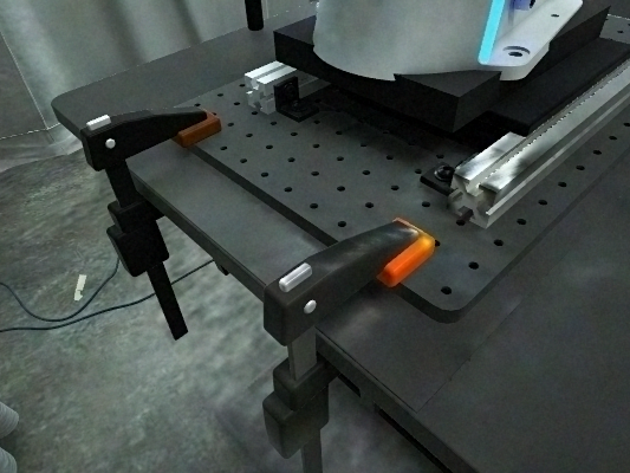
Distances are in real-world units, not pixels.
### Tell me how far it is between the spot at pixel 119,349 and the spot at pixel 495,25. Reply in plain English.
It's about 112.5 cm.

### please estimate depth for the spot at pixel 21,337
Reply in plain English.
It's roughly 118.7 cm from the lens.

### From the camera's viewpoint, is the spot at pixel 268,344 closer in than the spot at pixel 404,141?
No.

